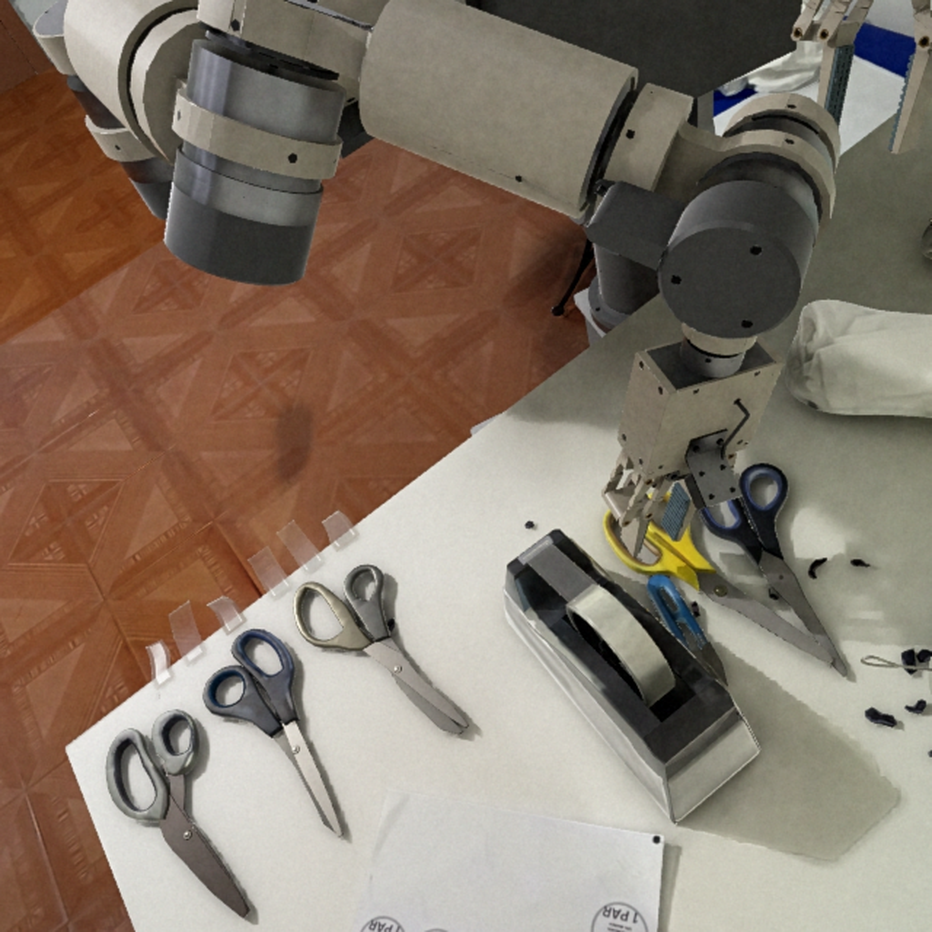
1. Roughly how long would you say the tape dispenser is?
approximately 20.9 centimeters
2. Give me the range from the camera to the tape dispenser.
approximately 57.3 centimeters
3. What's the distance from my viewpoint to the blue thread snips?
approximately 62.9 centimeters
